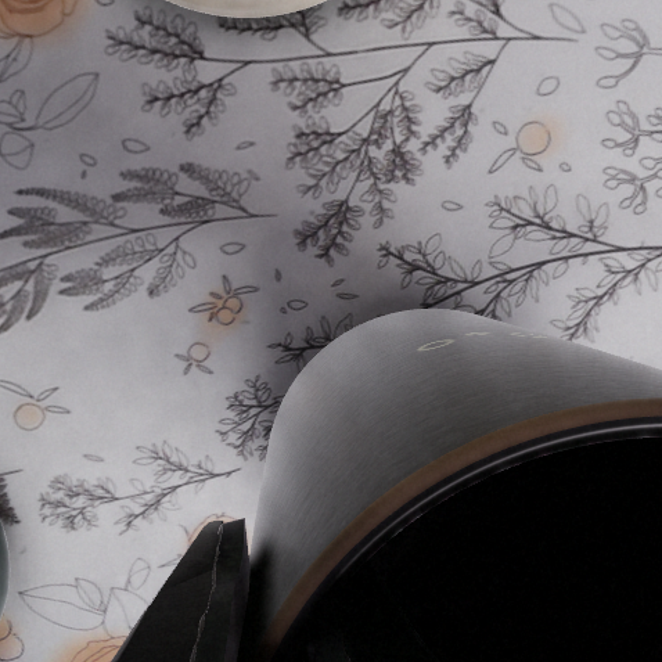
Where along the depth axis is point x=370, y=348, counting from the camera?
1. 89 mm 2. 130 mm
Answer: 2
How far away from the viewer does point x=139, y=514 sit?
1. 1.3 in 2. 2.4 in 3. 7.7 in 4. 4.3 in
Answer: 3
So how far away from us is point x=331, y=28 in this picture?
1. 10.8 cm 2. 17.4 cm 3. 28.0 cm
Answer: 2
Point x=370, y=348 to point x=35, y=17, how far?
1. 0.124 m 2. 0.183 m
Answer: 1
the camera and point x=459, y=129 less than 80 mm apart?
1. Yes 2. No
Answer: 2
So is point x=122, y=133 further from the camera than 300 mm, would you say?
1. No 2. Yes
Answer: 1
